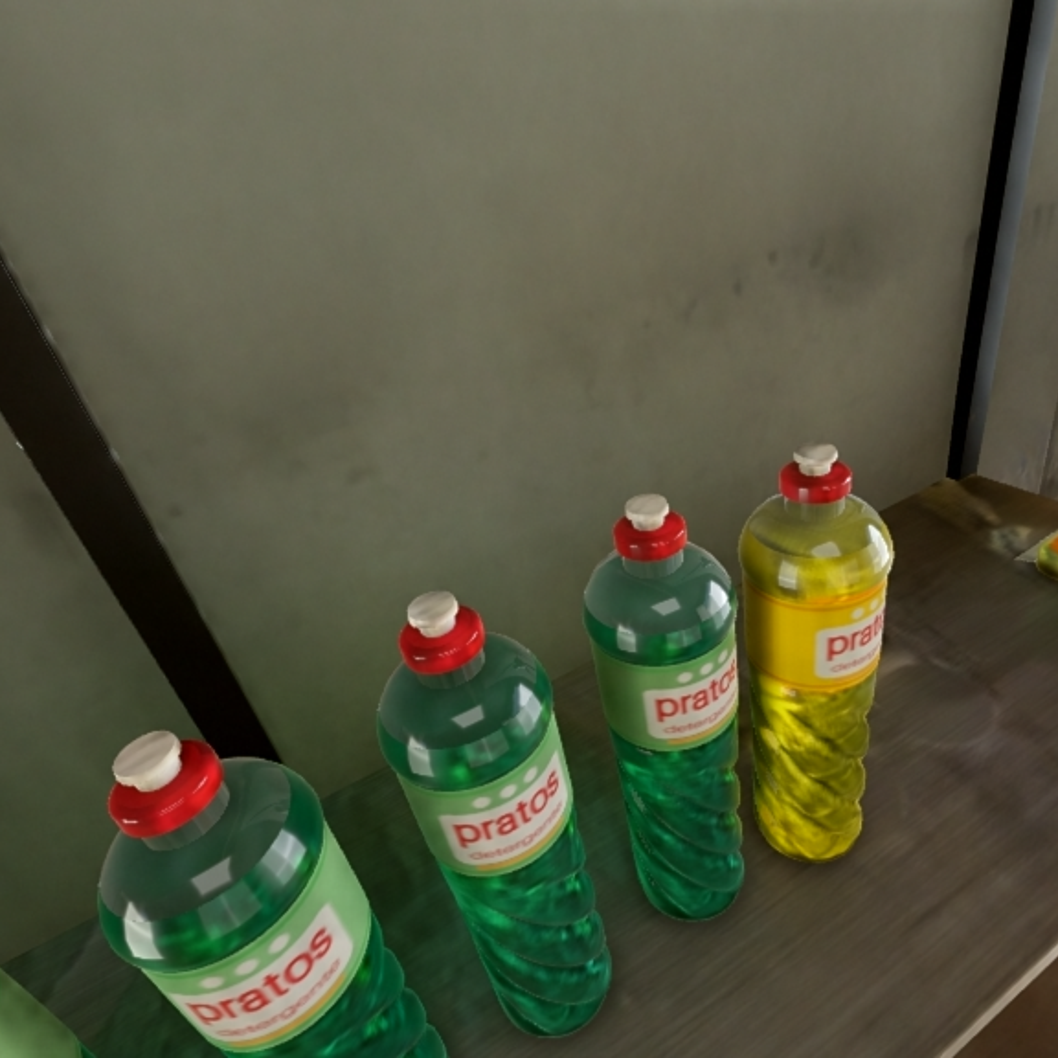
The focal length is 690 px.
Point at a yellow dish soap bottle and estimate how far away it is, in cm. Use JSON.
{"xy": [792, 667], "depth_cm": 30.4}
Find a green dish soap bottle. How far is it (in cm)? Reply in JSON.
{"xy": [256, 882], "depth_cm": 19.2}
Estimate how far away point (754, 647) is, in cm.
32.0
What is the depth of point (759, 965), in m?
0.34
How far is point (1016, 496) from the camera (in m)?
0.65
